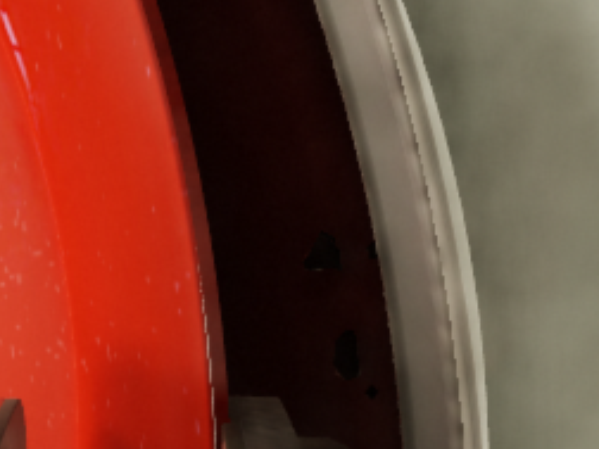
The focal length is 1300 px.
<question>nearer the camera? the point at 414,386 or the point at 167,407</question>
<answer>the point at 414,386</answer>
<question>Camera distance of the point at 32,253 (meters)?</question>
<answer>0.177 meters</answer>
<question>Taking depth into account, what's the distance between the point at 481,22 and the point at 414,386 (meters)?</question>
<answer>0.071 meters</answer>
